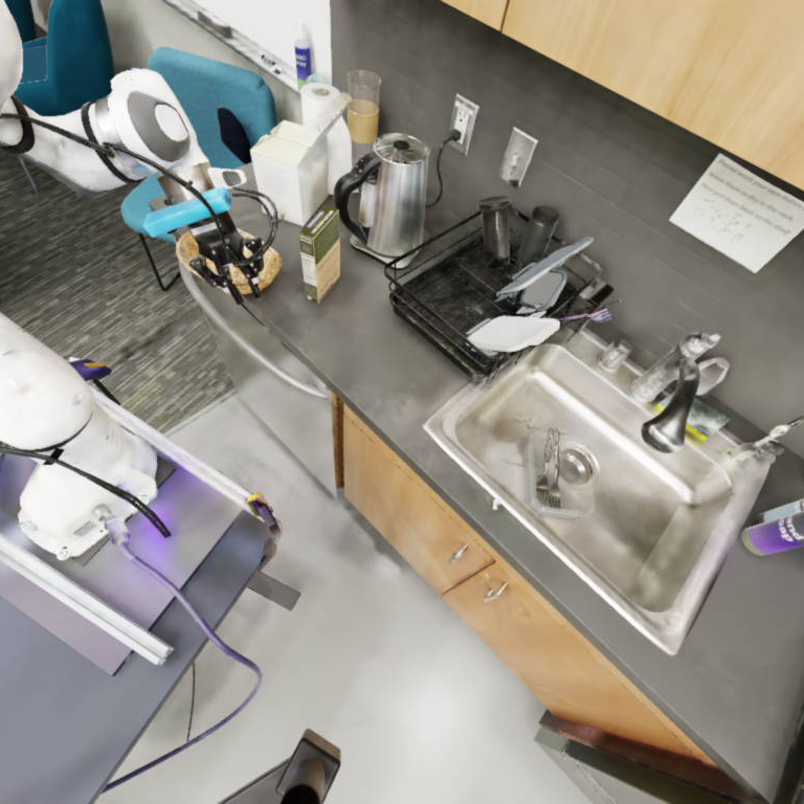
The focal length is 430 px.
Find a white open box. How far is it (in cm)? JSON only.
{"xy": [282, 155], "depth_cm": 94.8}
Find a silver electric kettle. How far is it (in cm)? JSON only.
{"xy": [394, 217], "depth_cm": 93.9}
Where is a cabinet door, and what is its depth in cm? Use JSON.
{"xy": [429, 529], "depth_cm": 103.1}
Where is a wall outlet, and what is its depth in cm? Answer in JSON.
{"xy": [466, 121], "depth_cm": 98.0}
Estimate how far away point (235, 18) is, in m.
1.558
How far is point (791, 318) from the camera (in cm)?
76.8
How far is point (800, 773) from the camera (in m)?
0.590
